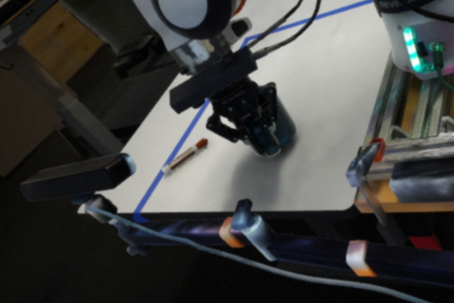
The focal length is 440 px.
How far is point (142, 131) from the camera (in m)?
1.23
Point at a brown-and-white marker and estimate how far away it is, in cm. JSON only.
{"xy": [176, 162], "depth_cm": 97.3}
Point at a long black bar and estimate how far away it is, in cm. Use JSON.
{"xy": [426, 173], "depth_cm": 54.6}
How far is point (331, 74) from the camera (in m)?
0.92
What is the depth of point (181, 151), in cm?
102.6
